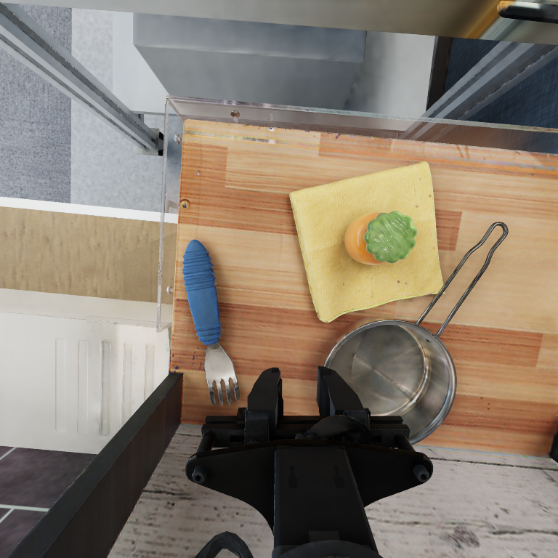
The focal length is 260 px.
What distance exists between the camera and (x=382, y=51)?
1.736 ft

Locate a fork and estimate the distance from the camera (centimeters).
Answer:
(208, 316), 19.8 centimeters

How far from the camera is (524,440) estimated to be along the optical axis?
226mm

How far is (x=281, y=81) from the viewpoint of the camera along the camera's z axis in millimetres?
446

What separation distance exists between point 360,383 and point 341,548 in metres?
0.167

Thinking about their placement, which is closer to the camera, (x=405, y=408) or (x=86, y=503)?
(x=86, y=503)

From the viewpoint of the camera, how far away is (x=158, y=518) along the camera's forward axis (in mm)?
146

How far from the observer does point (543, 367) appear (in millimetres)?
218

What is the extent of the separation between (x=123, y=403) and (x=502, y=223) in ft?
1.067

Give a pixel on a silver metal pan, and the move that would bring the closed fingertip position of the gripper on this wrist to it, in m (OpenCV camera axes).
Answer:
(422, 377), offset (0.109, 0.013, 0.048)

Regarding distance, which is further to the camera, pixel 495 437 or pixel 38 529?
pixel 495 437

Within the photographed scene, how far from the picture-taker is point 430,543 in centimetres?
14.8

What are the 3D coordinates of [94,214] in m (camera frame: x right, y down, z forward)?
(-0.232, -0.081, 0.322)

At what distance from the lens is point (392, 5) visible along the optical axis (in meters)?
0.203

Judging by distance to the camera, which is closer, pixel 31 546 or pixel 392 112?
pixel 31 546

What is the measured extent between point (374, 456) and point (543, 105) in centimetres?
57.7

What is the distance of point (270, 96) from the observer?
0.490 m

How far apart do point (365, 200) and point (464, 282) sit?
0.108m

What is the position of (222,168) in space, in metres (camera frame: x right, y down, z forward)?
(-0.044, -0.086, 0.200)
